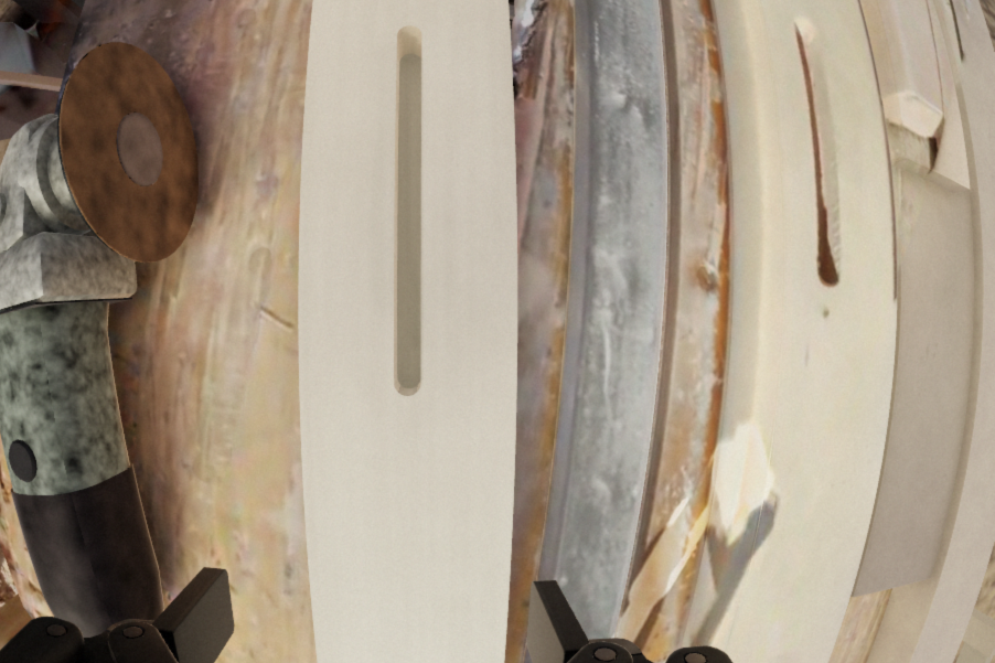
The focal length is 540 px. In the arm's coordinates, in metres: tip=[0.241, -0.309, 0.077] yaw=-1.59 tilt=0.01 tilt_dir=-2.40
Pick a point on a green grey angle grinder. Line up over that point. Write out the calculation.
Green grey angle grinder: at (128, 123)
Spot straight below the gripper: (390, 527)
Error right in the image ≈ -0.112 m
Error up in the image ≈ 0.162 m
Image right, in the arm's axes = (cos(yaw), sin(yaw)) = (cos(-1.59), sin(-1.59)) = (-0.019, -1.000)
Image up, in the arm's axes = (-sin(yaw), cos(yaw)) = (1.000, -0.019)
Move = error right · image right + error up · image up = -0.112 · (-0.019, -1.000) + 0.162 · (1.000, -0.019) = (0.164, 0.109) m
Target = tip + move = (0.241, -0.309) + (0.164, 0.109) = (0.405, -0.200) m
Length of the move = √(0.164² + 0.109²) = 0.197 m
Lined up before the move (within 0.02 m)? 0.197 ≥ 0.02, so no
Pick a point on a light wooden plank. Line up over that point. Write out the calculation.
Light wooden plank: at (397, 356)
Spot straight below the gripper: (390, 527)
Error right in the image ≈ 0.001 m
Error up in the image ≈ 0.065 m
Image right, in the arm's axes = (cos(yaw), sin(yaw)) = (cos(-1.59), sin(-1.59)) = (-0.019, -1.000)
Image up, in the arm's axes = (-sin(yaw), cos(yaw)) = (1.000, -0.019)
Move = error right · image right + error up · image up = 0.001 · (-0.019, -1.000) + 0.065 · (1.000, -0.019) = (0.065, -0.002) m
Target = tip + move = (0.241, -0.309) + (0.065, -0.002) = (0.306, -0.311) m
Length of the move = √(0.065² + (-0.002)²) = 0.065 m
Lined up before the move (within 0.02 m)? 0.065 ≥ 0.02, so no
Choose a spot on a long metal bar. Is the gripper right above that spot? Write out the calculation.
Long metal bar: at (605, 149)
Spot straight below the gripper: (390, 527)
Error right in the image ≈ 0.096 m
Error up in the image ≈ 0.167 m
Image right, in the arm's axes = (cos(yaw), sin(yaw)) = (cos(-1.59), sin(-1.59)) = (-0.019, -1.000)
Image up, in the arm's axes = (-sin(yaw), cos(yaw)) = (1.000, -0.019)
Move = error right · image right + error up · image up = 0.096 · (-0.019, -1.000) + 0.167 · (1.000, -0.019) = (0.165, -0.099) m
Target = tip + move = (0.241, -0.309) + (0.165, -0.099) = (0.406, -0.408) m
Length of the move = √(0.165² + (-0.099)²) = 0.192 m
Lined up (within 0.02 m)? 0.192 ≥ 0.02, so no
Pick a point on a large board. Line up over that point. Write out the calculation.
Large board: at (836, 161)
Spot straight below the gripper: (390, 527)
Error right in the image ≈ 0.208 m
Error up in the image ≈ 0.168 m
Image right, in the arm's axes = (cos(yaw), sin(yaw)) = (cos(-1.59), sin(-1.59)) = (-0.019, -1.000)
Image up, in the arm's axes = (-sin(yaw), cos(yaw)) = (1.000, -0.019)
Move = error right · image right + error up · image up = 0.208 · (-0.019, -1.000) + 0.168 · (1.000, -0.019) = (0.164, -0.211) m
Target = tip + move = (0.241, -0.309) + (0.164, -0.211) = (0.405, -0.520) m
Length of the move = √(0.164² + (-0.211)²) = 0.267 m
Lined up before the move (within 0.02 m)? 0.267 ≥ 0.02, so no
